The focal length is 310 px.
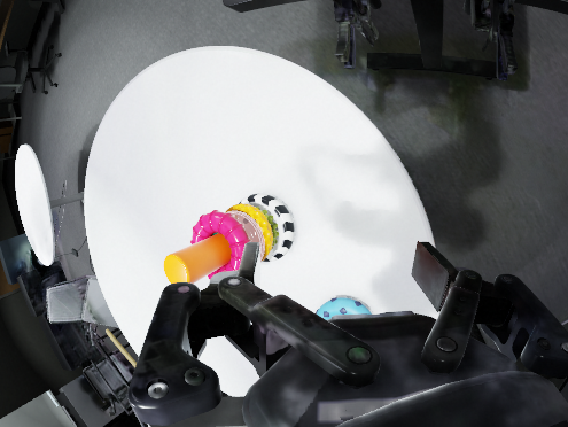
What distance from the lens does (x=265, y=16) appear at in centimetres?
147.4

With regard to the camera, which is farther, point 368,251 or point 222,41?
point 222,41

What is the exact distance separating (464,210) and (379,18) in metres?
0.982

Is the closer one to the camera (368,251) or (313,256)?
(368,251)

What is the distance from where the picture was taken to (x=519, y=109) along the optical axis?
3.378 ft

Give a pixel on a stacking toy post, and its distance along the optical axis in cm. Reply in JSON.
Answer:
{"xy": [201, 262], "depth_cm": 31.7}

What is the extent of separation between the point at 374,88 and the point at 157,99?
1106 mm

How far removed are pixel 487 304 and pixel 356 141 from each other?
300mm

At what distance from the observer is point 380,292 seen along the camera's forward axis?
40.9 centimetres

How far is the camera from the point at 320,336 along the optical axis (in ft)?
0.254

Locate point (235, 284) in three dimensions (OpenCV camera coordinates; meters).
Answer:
(-0.018, 0.026, 0.110)

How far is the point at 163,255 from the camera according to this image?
61.3 centimetres

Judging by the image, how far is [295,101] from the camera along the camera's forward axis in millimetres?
404

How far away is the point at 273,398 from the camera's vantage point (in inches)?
2.53

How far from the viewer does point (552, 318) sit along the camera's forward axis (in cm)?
7.9

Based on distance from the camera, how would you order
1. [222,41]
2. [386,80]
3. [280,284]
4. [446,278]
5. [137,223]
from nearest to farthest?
[446,278] < [280,284] < [137,223] < [386,80] < [222,41]

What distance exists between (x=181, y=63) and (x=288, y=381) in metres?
0.542

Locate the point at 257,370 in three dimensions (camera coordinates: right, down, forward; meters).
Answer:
(-0.009, 0.057, 0.101)
